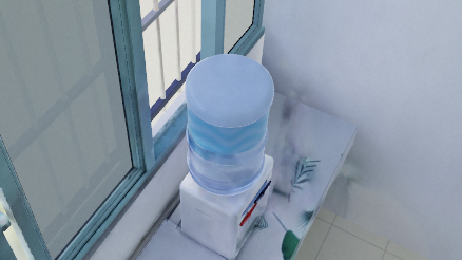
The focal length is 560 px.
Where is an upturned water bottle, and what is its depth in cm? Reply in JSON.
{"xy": [215, 98], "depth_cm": 157.7}
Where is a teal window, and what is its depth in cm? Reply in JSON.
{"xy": [166, 140], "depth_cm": 204.0}
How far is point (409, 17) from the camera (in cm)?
205.8
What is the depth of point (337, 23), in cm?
225.1
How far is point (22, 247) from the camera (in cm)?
150.7
